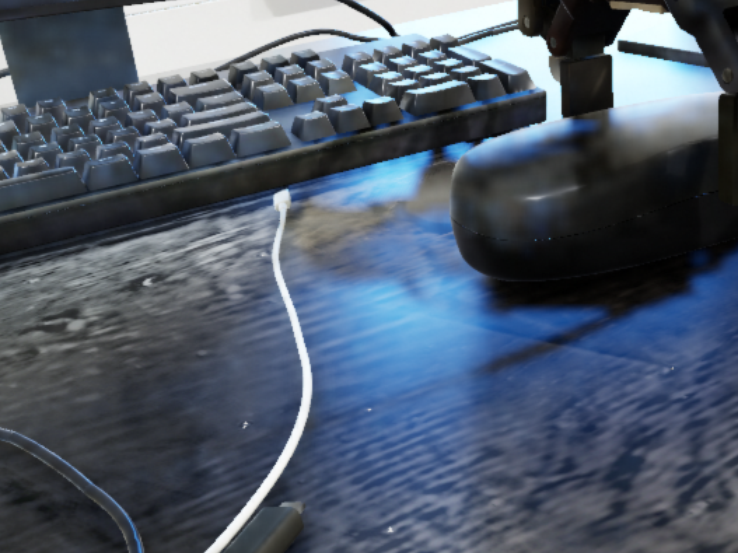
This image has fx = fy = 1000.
the black keyboard at column 199, row 122 or the spot at column 692, row 312 farther away: The black keyboard at column 199, row 122
the black cable at column 252, row 552 to the black keyboard at column 199, row 122 straight line: 33.4 cm
proximity winner the black cable at column 252, row 552 vs the spot at column 644, row 58: The black cable at column 252, row 552
dist the spot at column 558, row 3 to the spot at column 644, row 94: 19.7 cm
depth gap the spot at column 247, row 339 vs the spot at column 440, row 485: 9.4 cm
